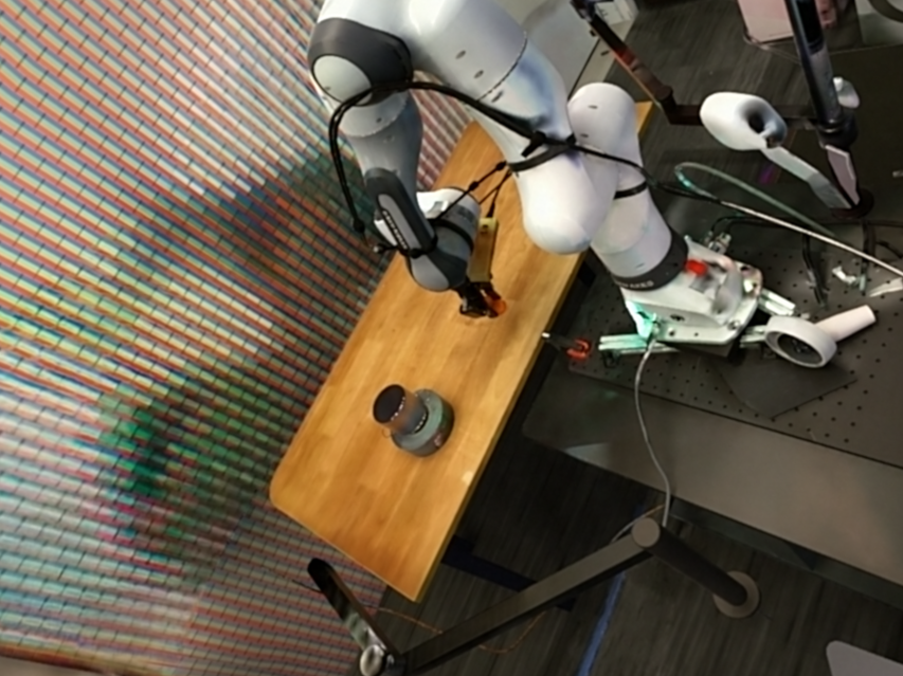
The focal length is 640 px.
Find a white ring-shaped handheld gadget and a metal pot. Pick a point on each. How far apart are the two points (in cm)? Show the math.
White ring-shaped handheld gadget: at (796, 344), depth ≈ 94.8 cm
Metal pot: at (410, 408), depth ≈ 132.0 cm
Offset in the image plane ≈ 62.1 cm
Depth offset = 132.0 - 94.8 = 37.2 cm
Distance = sqrt(offset in the image plane^2 + depth offset^2) = sqrt(62.1^2 + 37.2^2) = 72.4 cm
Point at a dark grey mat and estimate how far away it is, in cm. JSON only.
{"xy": [774, 379], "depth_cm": 98.6}
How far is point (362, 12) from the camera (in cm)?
69.6
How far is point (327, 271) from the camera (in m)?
1.898
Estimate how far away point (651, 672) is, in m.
1.608
